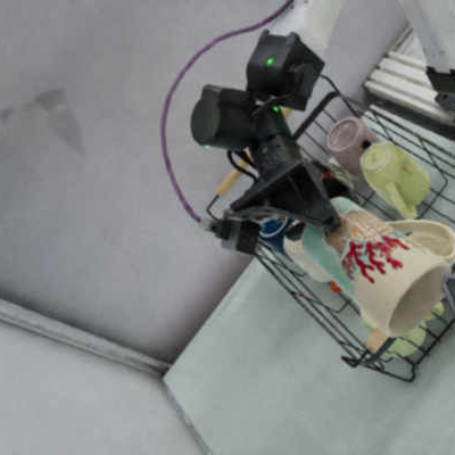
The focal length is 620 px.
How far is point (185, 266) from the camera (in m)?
1.228
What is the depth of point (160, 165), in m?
1.104
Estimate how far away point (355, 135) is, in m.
1.081
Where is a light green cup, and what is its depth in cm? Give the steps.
Location: (387, 162)
Endpoints: (366, 150), (422, 200)
Size in the image = sqrt((422 - 366)^2 + (200 - 150)^2) = 75 px
Real size: about 12.9 cm
Depth = focal length * real size / size in the image = 620 * 12.9 / 75 = 106.6 cm
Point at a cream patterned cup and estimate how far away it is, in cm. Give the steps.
Location: (391, 269)
Endpoints: (334, 197), (439, 302)
Size in the image = sqrt((439 - 334)^2 + (302 - 197)^2) = 148 px
Real size: about 15.4 cm
Depth = focal length * real size / size in the image = 620 * 15.4 / 148 = 64.5 cm
